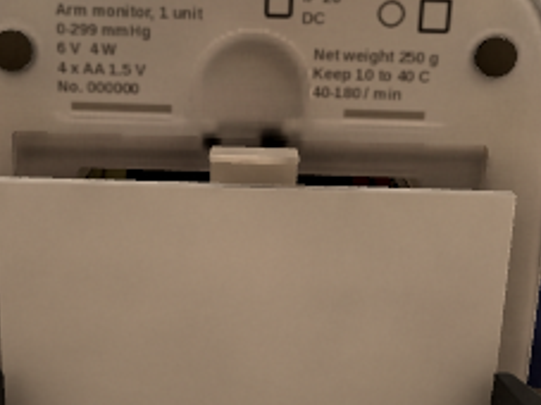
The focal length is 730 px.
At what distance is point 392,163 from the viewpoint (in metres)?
0.114

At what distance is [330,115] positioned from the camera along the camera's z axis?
109mm

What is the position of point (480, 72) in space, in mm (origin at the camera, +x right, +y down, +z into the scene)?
(31, -19, 107)

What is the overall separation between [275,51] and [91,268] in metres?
0.041

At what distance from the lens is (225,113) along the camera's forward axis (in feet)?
0.356

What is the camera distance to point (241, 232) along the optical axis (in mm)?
102

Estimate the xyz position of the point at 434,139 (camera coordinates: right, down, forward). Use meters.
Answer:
(0.025, -0.010, 0.111)

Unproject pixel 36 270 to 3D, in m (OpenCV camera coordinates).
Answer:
(-0.033, 0.009, 0.103)

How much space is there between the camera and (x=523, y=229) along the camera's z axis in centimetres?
11.7

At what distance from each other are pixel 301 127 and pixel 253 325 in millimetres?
29

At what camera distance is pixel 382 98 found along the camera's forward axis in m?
0.108

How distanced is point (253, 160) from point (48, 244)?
3.1 centimetres

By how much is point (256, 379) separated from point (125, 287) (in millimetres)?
23

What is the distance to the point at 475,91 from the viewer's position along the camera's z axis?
0.108m

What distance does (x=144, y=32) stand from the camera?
10.4 centimetres

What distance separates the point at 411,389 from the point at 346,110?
4.1 centimetres

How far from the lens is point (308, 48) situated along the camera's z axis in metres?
0.105
